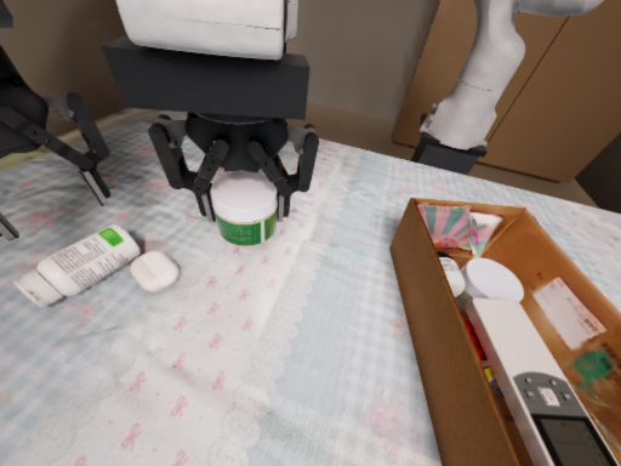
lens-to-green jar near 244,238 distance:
26.4 cm
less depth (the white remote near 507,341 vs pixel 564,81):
the white remote near 507,341
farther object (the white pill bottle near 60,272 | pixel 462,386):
the white pill bottle near 60,272
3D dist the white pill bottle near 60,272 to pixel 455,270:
43.5 cm
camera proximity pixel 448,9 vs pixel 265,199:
pixel 265,199
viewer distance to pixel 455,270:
30.0 cm
